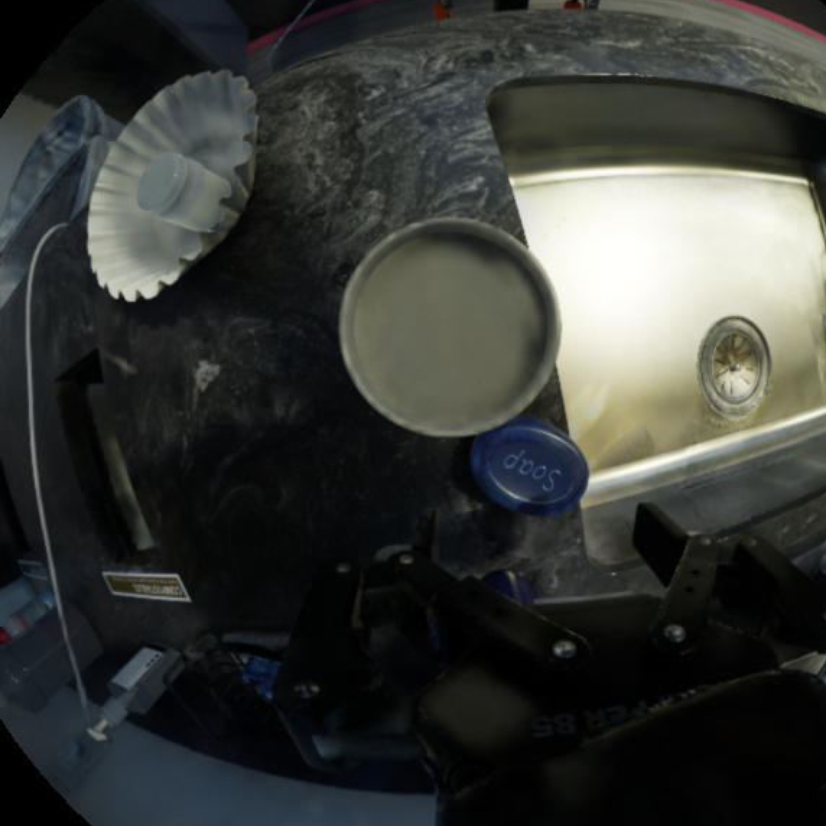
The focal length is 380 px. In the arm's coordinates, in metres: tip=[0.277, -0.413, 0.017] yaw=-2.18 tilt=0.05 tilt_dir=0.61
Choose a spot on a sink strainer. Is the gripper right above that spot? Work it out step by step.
Sink strainer: at (738, 361)
Where the gripper would land: (522, 472)
Gap right in the image ≈ 0.296 m
Gap up in the image ≈ 0.071 m
Image right, in the arm's axes = (cos(yaw), sin(yaw)) = (cos(-2.18), sin(-2.18)) = (-0.572, -0.820)
Image up, in the arm's axes = (-sin(yaw), cos(yaw)) = (0.820, -0.572)
Move = gap right × image right + gap up × image up = 0.296 × (-0.572, -0.820) + 0.071 × (0.820, -0.572) = (-0.111, -0.283) m
Target = tip + move = (0.277, -0.413) + (-0.111, -0.283) = (0.166, -0.696) m
Distance to move = √((-0.111)² + (-0.283)²) = 0.304 m
Lined up (within 0.02 m)? 0.304 ≥ 0.02, so no
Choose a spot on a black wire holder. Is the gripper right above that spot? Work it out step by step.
Black wire holder: at (262, 651)
Where the gripper would land: (522, 472)
Gap right in the image ≈ -0.197 m
Gap up in the image ≈ -0.156 m
Image right, in the arm's axes = (cos(yaw), sin(yaw)) = (cos(-2.18), sin(-2.18)) = (-0.572, -0.820)
Image up, in the arm's axes = (-sin(yaw), cos(yaw)) = (0.820, -0.572)
Move = gap right × image right + gap up × image up = -0.197 × (-0.572, -0.820) + (-0.156) × (0.820, -0.572) = (-0.015, 0.251) m
Target = tip + move = (0.277, -0.413) + (-0.015, 0.251) = (0.262, -0.162) m
Distance to move = √((-0.015)² + 0.251²) = 0.251 m
Lined up (within 0.02 m)? 0.251 ≥ 0.02, so no
